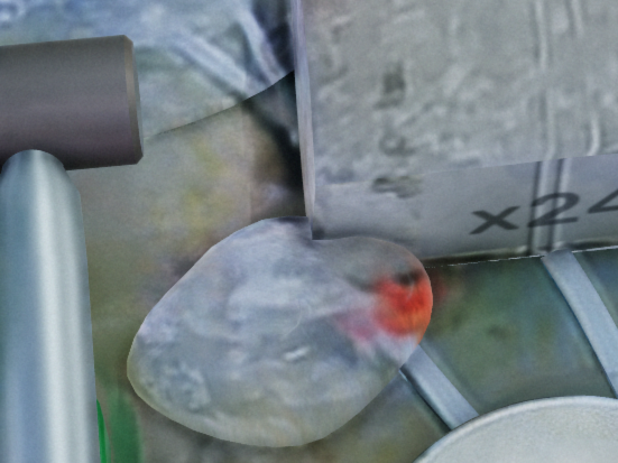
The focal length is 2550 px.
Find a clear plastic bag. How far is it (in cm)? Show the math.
Position in the image: (229, 334)
Edges: (188, 426), (376, 238)
Size in pixels = sqrt((376 - 188)^2 + (426 - 238)^2) = 266 px
Actual size: about 7.5 cm
Depth = focal length * actual size / size in pixels = 2550 * 7.5 / 266 = 71.9 cm
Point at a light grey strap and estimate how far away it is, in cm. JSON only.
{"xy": [593, 309], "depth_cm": 73.8}
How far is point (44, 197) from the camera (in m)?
0.408
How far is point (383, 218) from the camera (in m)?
0.713
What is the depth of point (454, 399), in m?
0.726
